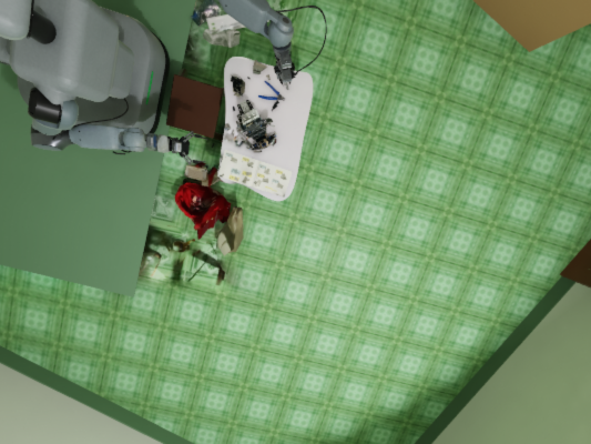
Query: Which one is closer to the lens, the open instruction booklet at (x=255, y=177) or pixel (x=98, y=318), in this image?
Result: I'd say the open instruction booklet at (x=255, y=177).
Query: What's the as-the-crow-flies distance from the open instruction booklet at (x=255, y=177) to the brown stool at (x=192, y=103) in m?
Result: Estimated: 0.51 meters.
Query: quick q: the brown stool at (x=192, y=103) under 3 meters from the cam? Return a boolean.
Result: True
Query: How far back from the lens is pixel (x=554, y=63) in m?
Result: Looks like 1.67 meters.
